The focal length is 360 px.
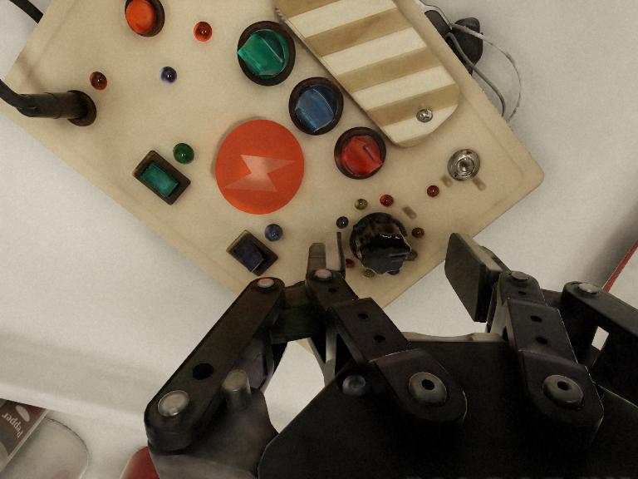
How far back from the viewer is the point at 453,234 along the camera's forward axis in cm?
15.7

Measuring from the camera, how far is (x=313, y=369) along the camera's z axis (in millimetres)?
254

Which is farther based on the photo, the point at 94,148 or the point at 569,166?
the point at 569,166

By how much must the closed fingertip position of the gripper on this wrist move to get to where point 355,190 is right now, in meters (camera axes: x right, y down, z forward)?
(-0.017, -0.028, 0.001)

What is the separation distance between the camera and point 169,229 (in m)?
0.176

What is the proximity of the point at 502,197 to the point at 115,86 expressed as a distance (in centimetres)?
17.7

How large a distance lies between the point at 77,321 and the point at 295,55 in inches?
8.37

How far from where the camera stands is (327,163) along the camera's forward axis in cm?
16.4

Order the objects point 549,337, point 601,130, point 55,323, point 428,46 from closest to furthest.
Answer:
point 549,337
point 428,46
point 601,130
point 55,323

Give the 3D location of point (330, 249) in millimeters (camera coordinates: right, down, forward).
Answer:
(4, 4, 143)

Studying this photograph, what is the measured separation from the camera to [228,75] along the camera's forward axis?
14.9 cm

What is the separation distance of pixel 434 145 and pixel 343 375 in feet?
0.378

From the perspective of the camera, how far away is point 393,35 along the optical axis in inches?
5.51

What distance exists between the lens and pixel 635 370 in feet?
0.314

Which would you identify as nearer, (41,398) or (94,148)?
(94,148)

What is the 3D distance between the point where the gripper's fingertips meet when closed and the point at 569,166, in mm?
115

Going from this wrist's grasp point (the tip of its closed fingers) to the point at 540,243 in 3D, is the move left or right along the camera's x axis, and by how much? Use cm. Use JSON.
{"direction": "right", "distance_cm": 9.8}

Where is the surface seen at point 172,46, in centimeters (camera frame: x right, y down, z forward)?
(-5.8, -7.6, 14.5)

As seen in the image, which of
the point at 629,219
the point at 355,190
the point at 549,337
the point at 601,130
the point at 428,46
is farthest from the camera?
the point at 629,219

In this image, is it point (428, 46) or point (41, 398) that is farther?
point (41, 398)

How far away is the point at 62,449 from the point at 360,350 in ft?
0.988

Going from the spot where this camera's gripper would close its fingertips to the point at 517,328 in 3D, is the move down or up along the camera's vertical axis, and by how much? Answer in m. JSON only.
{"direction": "down", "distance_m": 0.017}

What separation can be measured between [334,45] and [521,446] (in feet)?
0.455

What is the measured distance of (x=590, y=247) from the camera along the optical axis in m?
0.218

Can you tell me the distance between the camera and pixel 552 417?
6.3 cm

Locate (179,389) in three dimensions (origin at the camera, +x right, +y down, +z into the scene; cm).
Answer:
(-2.9, 3.1, 7.6)
